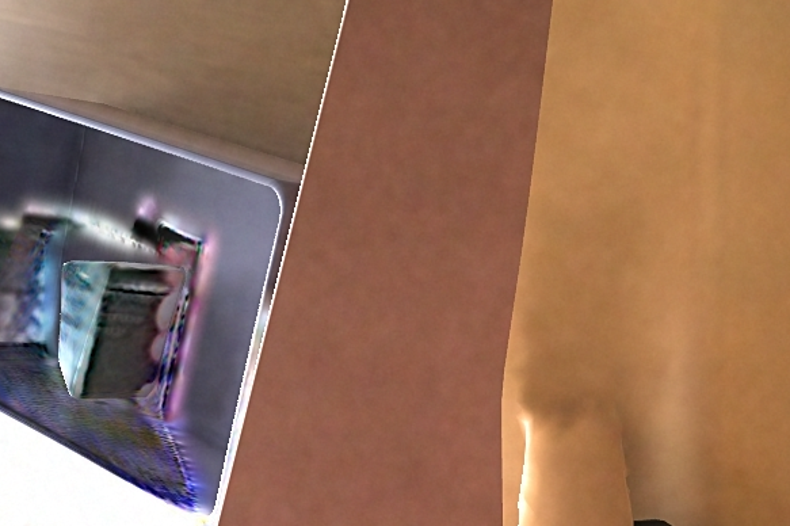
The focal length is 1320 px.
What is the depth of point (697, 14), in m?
0.11
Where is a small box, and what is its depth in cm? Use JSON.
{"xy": [122, 301], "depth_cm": 155.6}
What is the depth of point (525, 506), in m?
0.10
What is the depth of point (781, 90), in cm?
10.4
